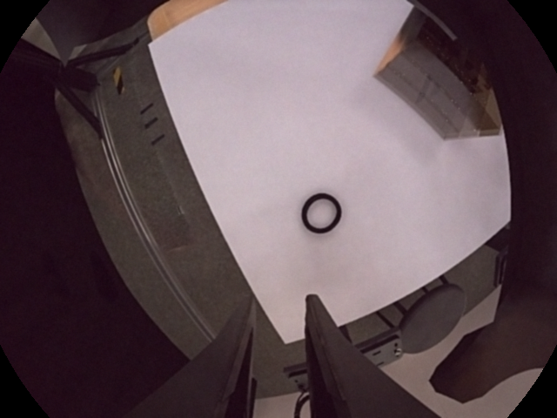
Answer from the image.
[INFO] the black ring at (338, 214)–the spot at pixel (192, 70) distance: 254 millimeters
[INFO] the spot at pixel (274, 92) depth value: 220 millimeters
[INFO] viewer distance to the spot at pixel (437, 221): 245 millimeters
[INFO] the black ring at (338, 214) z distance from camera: 237 millimeters
